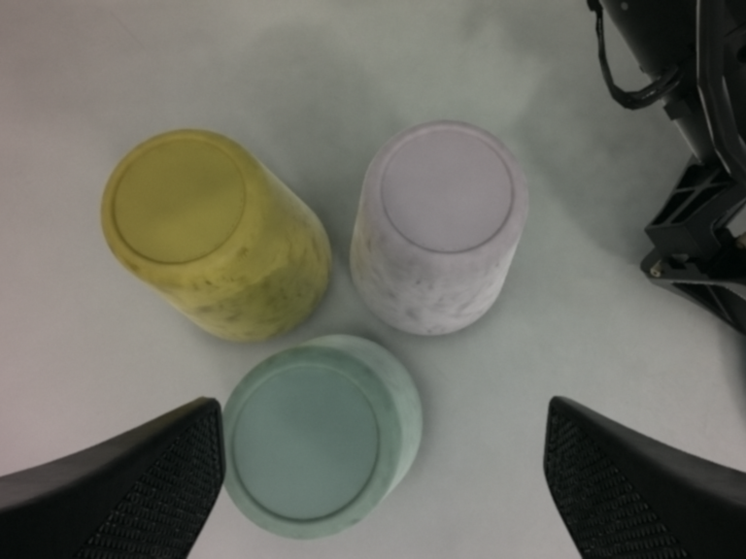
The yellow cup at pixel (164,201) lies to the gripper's left.
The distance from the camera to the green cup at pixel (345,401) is 141 millimetres.
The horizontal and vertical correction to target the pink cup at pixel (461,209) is 25 millimetres right and 52 millimetres up.
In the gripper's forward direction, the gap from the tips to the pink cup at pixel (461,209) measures 48 millimetres.
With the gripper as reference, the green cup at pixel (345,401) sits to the left.
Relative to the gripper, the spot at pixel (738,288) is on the right.
